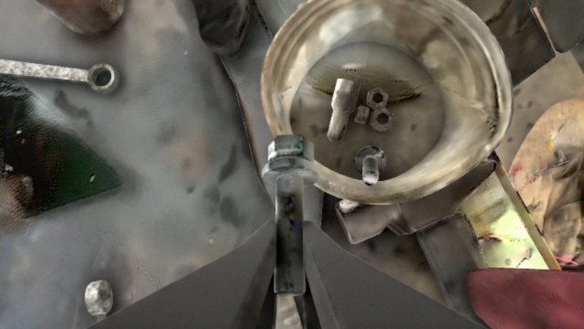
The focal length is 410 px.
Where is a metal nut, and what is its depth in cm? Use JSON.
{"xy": [372, 92], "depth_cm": 23.2}
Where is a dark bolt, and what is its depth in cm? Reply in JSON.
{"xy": [288, 172], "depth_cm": 11.8}
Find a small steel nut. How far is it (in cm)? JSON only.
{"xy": [375, 114], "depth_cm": 23.2}
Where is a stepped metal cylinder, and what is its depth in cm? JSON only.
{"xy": [347, 90], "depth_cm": 22.6}
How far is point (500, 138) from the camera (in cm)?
18.8
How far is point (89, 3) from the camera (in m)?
0.258
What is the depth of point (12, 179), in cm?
27.9
